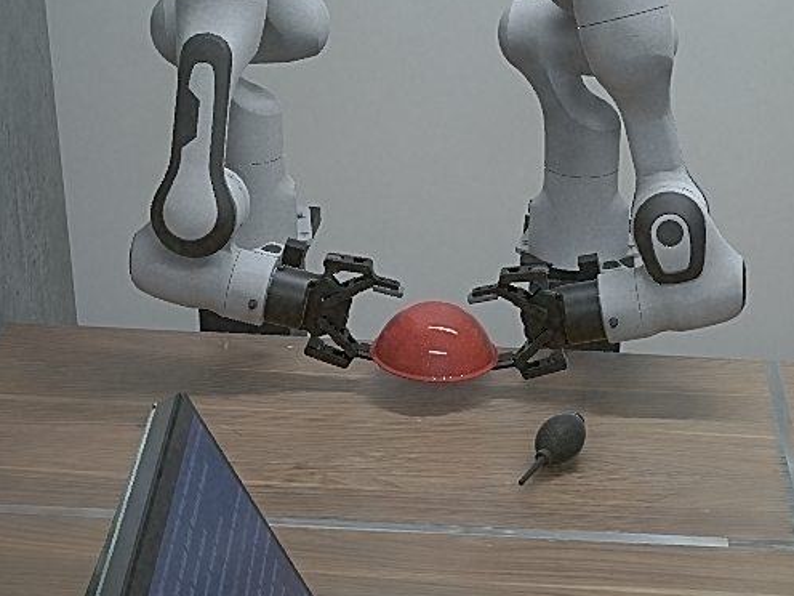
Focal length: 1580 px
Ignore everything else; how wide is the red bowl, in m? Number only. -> 0.15
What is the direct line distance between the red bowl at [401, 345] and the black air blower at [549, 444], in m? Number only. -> 0.25
